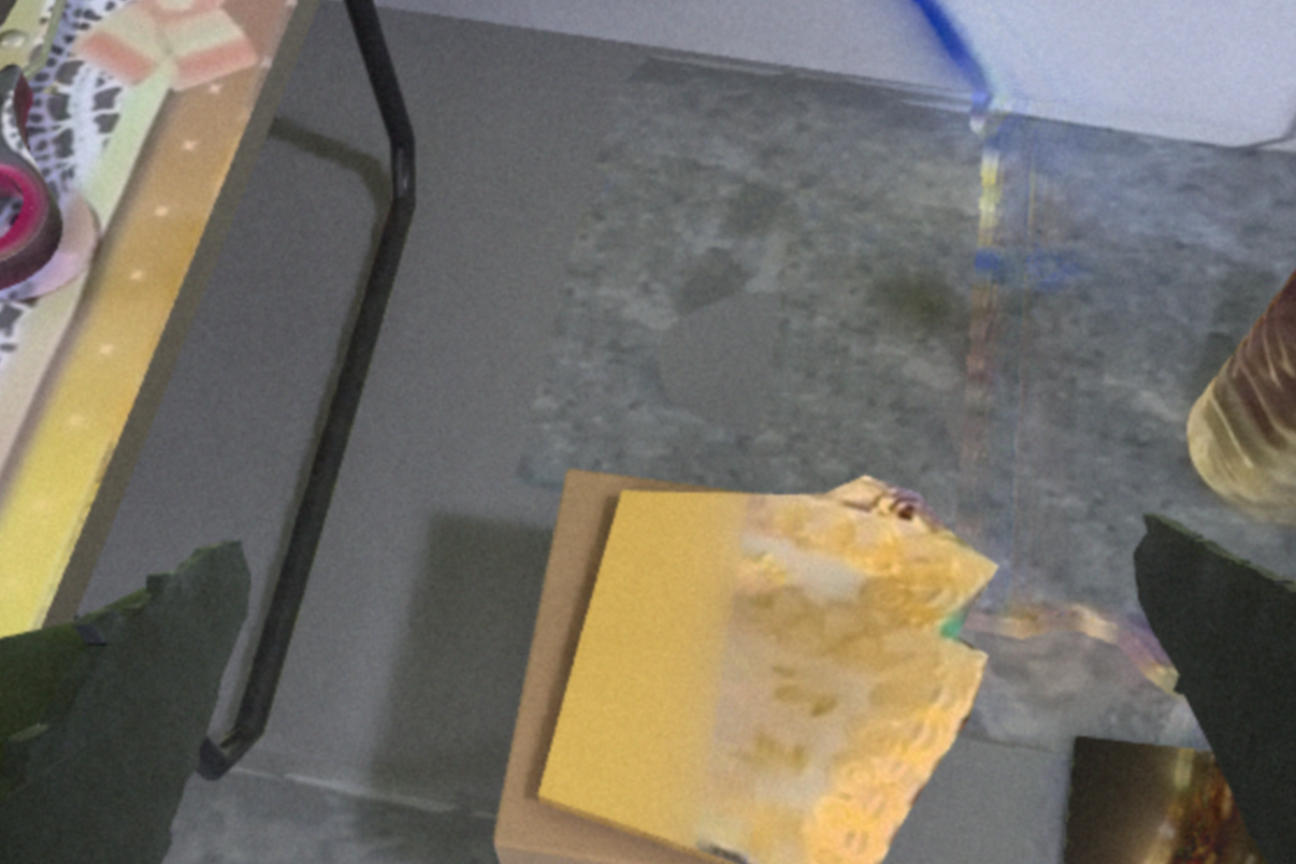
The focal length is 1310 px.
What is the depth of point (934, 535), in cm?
43.4
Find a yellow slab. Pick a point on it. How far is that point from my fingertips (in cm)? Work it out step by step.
Where the fingertips would meet: pixel (683, 525), depth ≈ 13.5 cm
Yellow slab: pixel (797, 756), depth ≈ 40.1 cm
Ahead = object depth - fingertip depth = 40.1 - 13.5 = 26.6 cm
Right of the fingertips ≈ 5.5 cm
Down from the fingertips ≈ 6.4 cm
Straight-line distance = √(ahead² + right² + down²) = √(26.6² + 5.5² + 6.4²) = 27.9 cm
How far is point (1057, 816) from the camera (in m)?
0.48
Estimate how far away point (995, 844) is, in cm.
47.8
